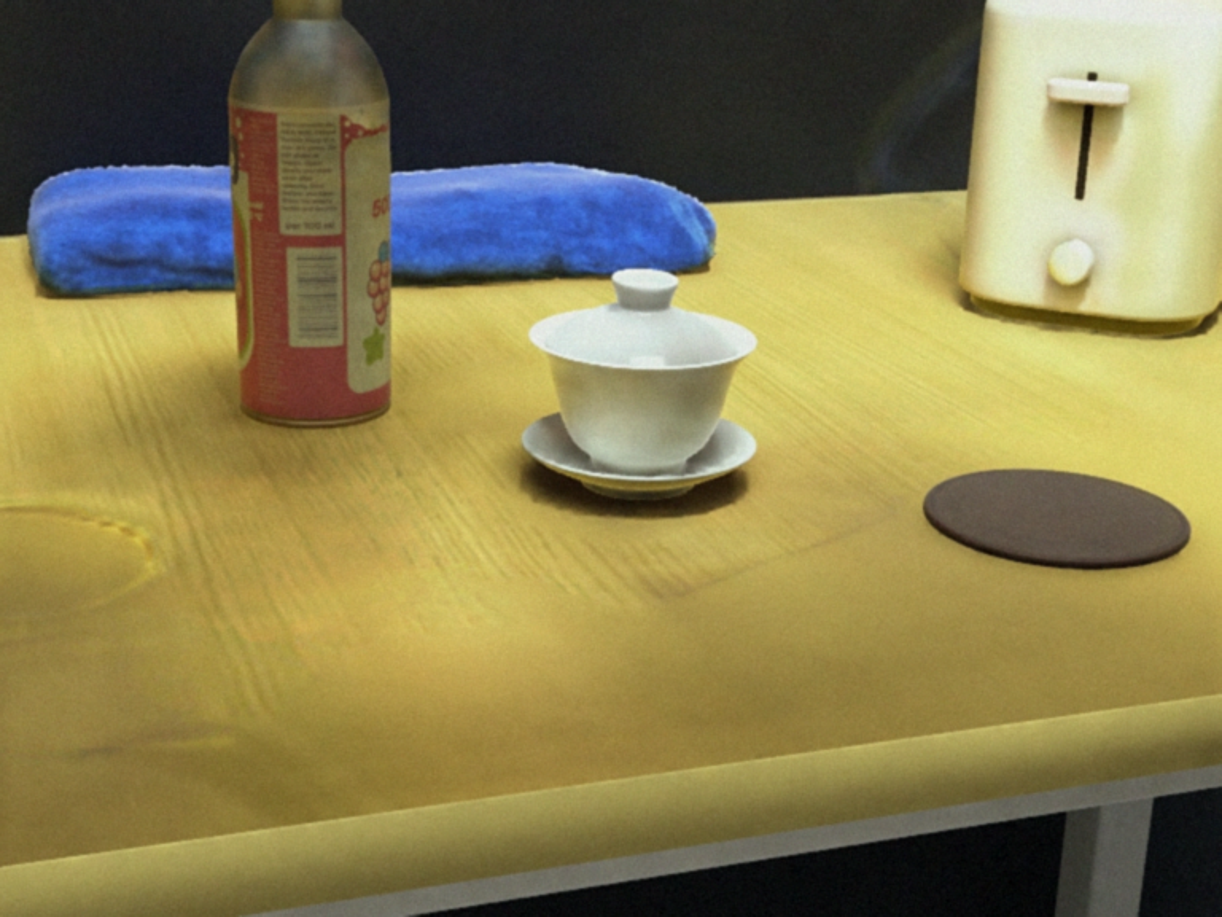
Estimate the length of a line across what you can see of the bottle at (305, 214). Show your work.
Real span: about 6.5 cm
Edge pixels: (232, 214), (391, 214)
Span in pixels = 391 - 232 = 159 px
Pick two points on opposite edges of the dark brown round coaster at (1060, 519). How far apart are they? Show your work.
Real span: about 9.9 cm
Edge pixels: (923, 504), (1189, 534)
Span in pixels = sqrt((1189 - 923)^2 + (534 - 504)^2) = 268 px
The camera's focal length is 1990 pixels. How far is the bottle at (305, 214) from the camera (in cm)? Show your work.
Distance from the camera = focal length * real span / span in pixels = 1990 * 6.5 / 159 = 81.4 cm
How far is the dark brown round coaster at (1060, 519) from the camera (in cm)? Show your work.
Distance from the camera = focal length * real span / span in pixels = 1990 * 9.9 / 268 = 73.5 cm
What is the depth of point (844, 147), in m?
1.34
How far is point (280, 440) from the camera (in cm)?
82.2
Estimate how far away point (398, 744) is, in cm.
57.0
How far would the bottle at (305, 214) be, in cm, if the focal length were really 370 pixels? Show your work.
Distance from the camera = focal length * real span / span in pixels = 370 * 6.5 / 159 = 15.1 cm
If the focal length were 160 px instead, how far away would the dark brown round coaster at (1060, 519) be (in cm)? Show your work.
Distance from the camera = focal length * real span / span in pixels = 160 * 9.9 / 268 = 5.9 cm
